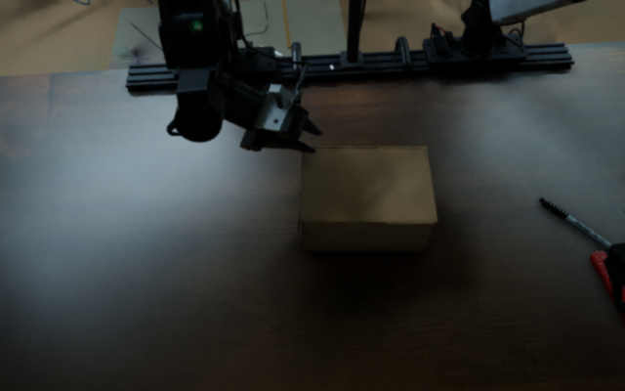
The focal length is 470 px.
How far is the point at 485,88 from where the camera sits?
930 millimetres

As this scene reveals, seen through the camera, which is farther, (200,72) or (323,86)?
(323,86)

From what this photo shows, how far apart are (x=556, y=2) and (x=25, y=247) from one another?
2.912ft

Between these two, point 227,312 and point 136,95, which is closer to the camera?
point 227,312

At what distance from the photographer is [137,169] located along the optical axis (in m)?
0.833

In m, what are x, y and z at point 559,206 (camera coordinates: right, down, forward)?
(0.416, 0.019, 0.784)

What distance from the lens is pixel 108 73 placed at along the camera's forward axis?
3.158 feet

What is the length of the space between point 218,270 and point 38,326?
0.887 ft

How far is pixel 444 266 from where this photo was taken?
72.9cm

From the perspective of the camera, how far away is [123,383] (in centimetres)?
64.2

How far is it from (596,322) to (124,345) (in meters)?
0.686

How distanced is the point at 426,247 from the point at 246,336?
1.022 feet

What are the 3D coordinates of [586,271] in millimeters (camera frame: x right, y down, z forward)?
(425, 118, 722)

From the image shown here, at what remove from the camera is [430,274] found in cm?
72.3

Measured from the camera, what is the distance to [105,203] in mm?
796

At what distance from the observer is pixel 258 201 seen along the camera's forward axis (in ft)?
2.609

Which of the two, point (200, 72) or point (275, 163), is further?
point (275, 163)
